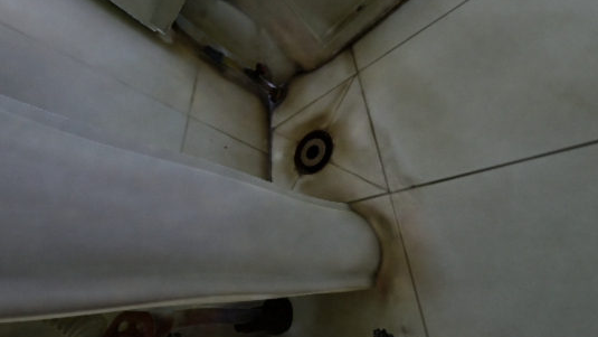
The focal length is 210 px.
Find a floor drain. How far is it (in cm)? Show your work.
Location: (304, 157)
Edge pixels: (297, 169), (330, 135)
Span in pixels = √((330 - 297)² + (169 - 135)²) = 47 px
Actual span ≈ 12.1 cm
Depth = focal length × actual span / span in pixels = 210 × 12.1 / 47 = 54.1 cm
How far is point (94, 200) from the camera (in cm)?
12.1
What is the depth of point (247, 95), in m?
0.650
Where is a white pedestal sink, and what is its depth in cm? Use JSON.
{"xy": [55, 194], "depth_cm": 11.1}
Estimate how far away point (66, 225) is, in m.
0.111
